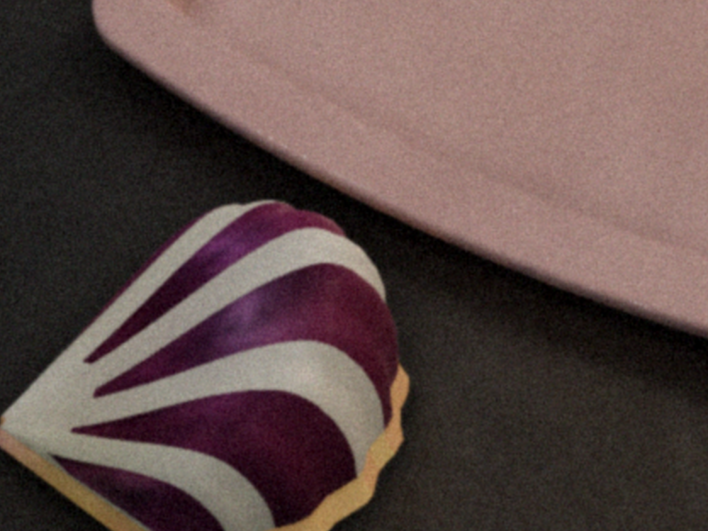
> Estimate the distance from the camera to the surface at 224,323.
about 6.8 inches
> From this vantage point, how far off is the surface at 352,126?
about 8.3 inches
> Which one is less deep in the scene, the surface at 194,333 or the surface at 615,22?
the surface at 194,333
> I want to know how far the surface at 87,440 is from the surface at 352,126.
about 2.7 inches
